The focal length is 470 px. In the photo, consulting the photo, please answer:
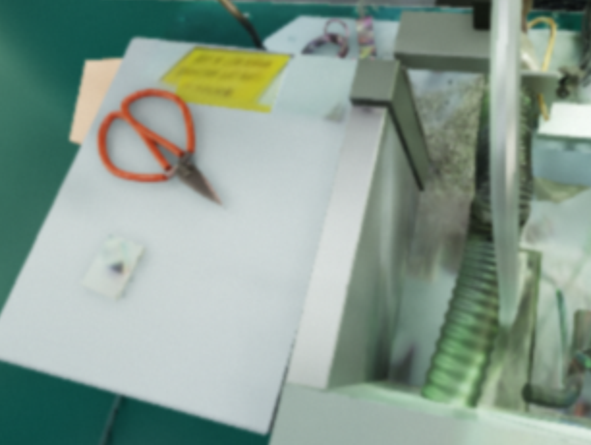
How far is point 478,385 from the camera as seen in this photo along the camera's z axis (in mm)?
270

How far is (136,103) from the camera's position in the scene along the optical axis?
1.206 feet

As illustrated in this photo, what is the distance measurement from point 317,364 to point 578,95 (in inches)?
13.57

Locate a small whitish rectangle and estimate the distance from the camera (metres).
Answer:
(116,277), 0.323 metres

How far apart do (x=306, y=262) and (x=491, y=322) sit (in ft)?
0.389

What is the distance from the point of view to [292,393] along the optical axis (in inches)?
9.69

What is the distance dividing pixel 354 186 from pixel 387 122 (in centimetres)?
5.0

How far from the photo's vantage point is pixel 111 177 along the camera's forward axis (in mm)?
355

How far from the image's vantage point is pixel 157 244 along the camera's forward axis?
324mm

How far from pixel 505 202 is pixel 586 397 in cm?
28.7

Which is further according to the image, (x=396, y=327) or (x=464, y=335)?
(x=396, y=327)

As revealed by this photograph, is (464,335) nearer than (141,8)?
Yes

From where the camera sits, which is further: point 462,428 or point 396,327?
point 396,327

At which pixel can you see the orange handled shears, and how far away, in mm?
[192, 180], 320 mm

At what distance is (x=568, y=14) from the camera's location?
1.395 ft

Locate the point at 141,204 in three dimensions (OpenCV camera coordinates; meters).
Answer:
(-0.091, -0.013, 0.338)

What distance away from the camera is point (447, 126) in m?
0.429

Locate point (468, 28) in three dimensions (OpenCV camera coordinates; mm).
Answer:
(107, -121, 265)

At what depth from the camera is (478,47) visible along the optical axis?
0.849ft
